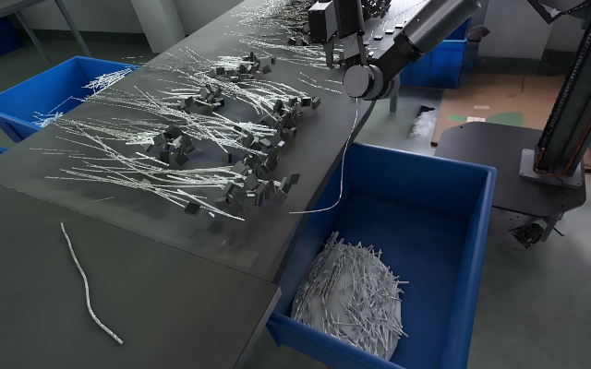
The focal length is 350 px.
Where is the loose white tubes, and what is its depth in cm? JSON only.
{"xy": [364, 315], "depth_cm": 77.3}
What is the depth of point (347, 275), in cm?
86.3
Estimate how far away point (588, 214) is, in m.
1.53
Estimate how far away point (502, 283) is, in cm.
135.3
